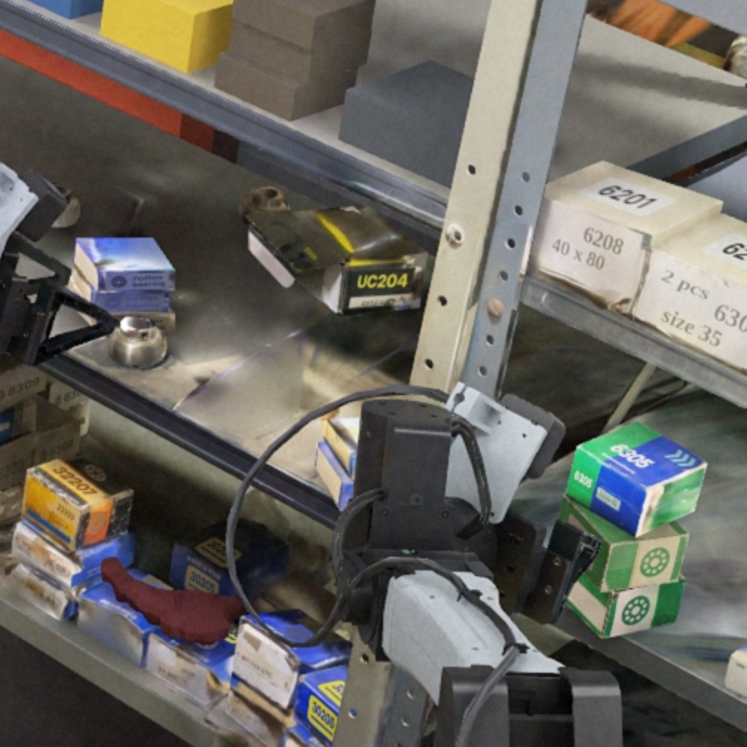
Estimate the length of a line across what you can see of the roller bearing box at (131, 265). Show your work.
Real size ≈ 8.3 cm
Edge pixels: (75, 265), (170, 265)
Size in pixels = 170 - 75 = 95 px
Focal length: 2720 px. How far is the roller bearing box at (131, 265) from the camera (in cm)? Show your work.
Distance from the camera = focal length · real size / size in pixels = 2720 · 8.3 / 95 = 237.6 cm
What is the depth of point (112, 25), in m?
2.120
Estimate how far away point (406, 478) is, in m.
1.646
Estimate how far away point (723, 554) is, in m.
2.047
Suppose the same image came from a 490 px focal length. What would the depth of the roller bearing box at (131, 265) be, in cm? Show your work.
Distance from the camera = focal length · real size / size in pixels = 490 · 8.3 / 95 = 42.8 cm
